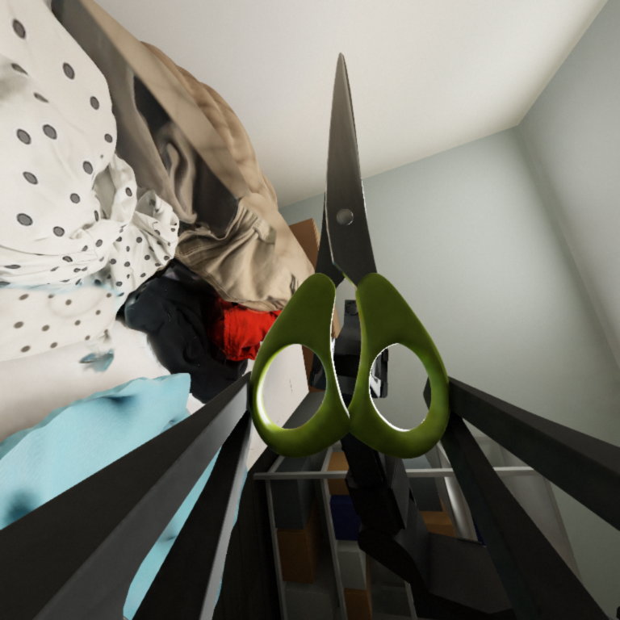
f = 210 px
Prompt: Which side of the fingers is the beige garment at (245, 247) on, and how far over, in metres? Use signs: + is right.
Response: -0.096

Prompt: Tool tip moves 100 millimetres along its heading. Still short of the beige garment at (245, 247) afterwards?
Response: yes

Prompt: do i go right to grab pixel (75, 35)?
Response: no

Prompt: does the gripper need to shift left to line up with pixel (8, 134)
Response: yes

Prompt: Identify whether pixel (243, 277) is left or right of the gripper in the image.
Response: left

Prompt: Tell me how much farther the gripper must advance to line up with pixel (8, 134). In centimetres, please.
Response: 5.3

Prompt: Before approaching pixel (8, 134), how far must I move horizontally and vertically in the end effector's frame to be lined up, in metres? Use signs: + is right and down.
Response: (-0.154, -0.100)

